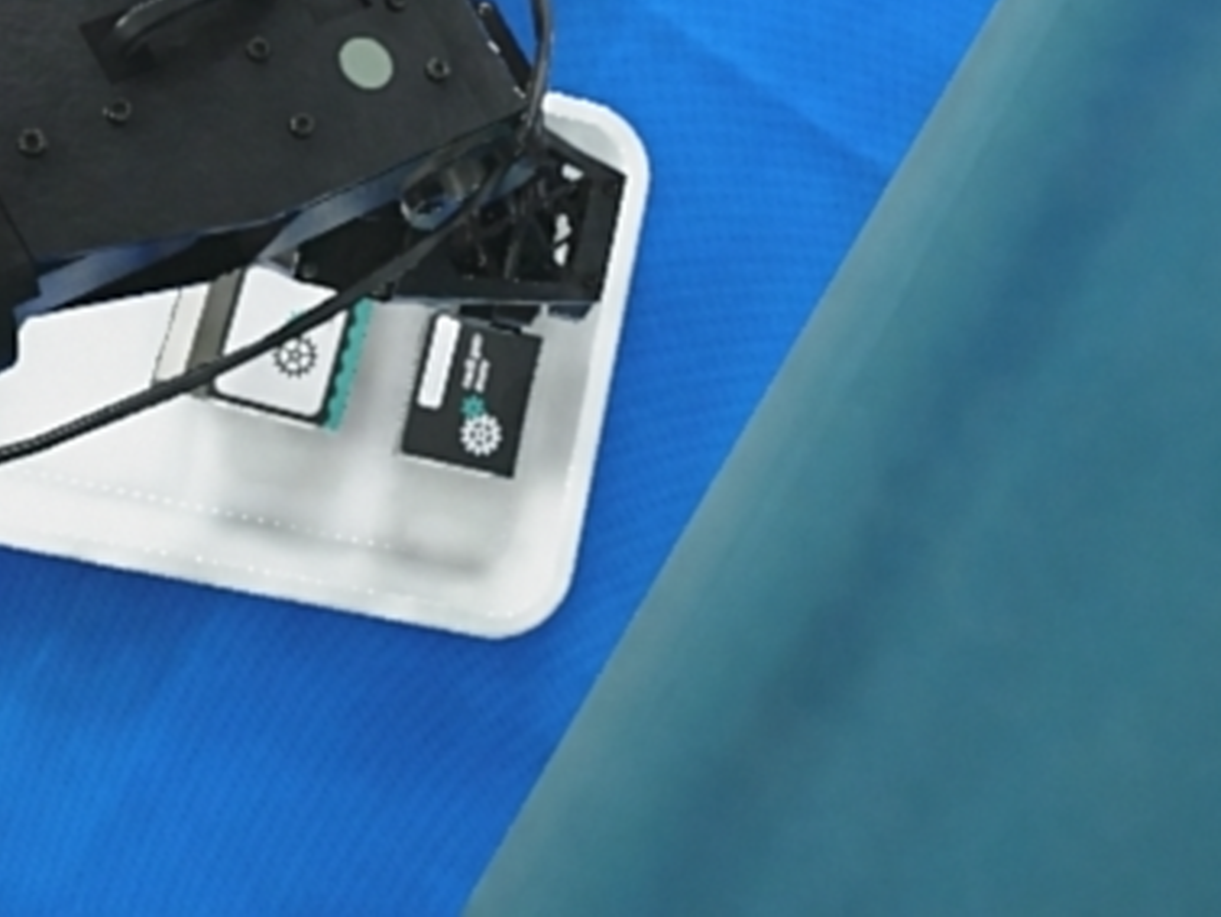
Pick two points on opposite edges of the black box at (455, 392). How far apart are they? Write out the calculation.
Physical size ≈ 4.8 cm
Edge pixels: (408, 382), (527, 409)
Apparent size = √((527 - 408)² + (409 - 382)²) = 122 px
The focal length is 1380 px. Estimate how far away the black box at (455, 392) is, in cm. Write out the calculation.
Distance from the camera = focal length × physical size / apparent size = 1380 × 4.8 / 122 = 54.3 cm
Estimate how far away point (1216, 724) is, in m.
0.292
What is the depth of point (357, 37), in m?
0.265
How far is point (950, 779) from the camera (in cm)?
37.1
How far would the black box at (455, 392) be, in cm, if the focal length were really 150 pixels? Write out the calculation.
Distance from the camera = focal length × physical size / apparent size = 150 × 4.8 / 122 = 5.9 cm
